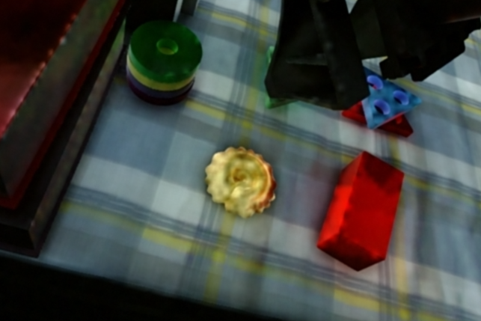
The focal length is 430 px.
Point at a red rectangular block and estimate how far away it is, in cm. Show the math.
Location: (367, 198)
Opposite edges: (346, 265), (382, 160)
Apparent size = sqrt((382 - 346)^2 + (265 - 160)^2) = 111 px
True size: about 6.6 cm
Depth = focal length * true size / apparent size = 430 * 6.6 / 111 = 25.6 cm
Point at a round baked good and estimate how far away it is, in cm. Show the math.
Location: (230, 185)
Opposite edges: (211, 163), (271, 200)
Apparent size = sqrt((271 - 211)^2 + (200 - 163)^2) = 70 px
True size: about 4.2 cm
Depth = focal length * true size / apparent size = 430 * 4.2 / 70 = 25.8 cm
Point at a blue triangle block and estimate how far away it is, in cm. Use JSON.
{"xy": [378, 98], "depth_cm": 30.6}
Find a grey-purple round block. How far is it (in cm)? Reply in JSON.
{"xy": [147, 89], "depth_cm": 26.1}
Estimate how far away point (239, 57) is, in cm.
31.3
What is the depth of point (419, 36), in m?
0.193
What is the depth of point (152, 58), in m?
0.251
